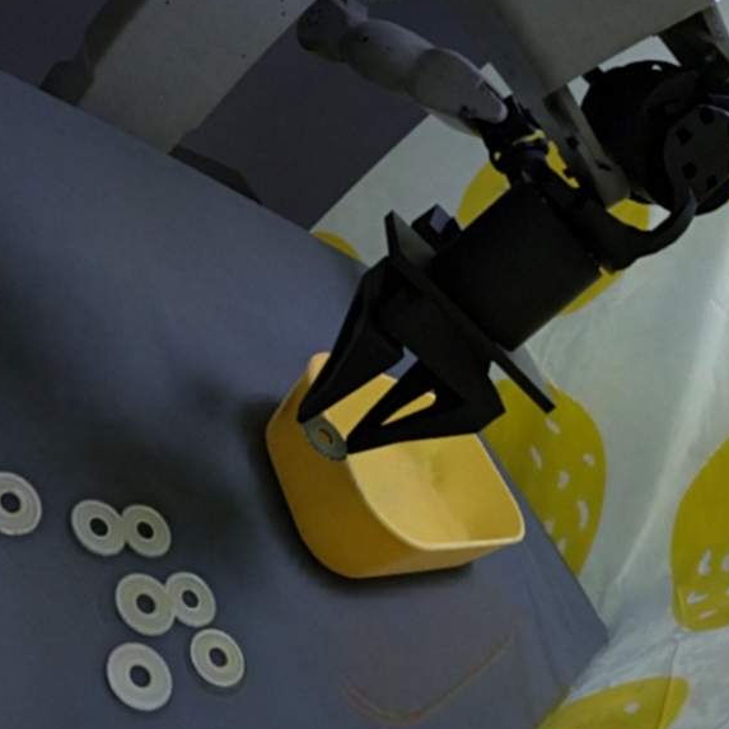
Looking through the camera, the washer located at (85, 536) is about 229 millimeters away.
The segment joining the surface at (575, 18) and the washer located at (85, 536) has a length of 301 millimeters.
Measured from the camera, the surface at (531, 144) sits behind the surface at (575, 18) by 446 millimeters.
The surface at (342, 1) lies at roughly 801 millimeters from the camera.
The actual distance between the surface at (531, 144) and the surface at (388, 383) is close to 362 millimeters.
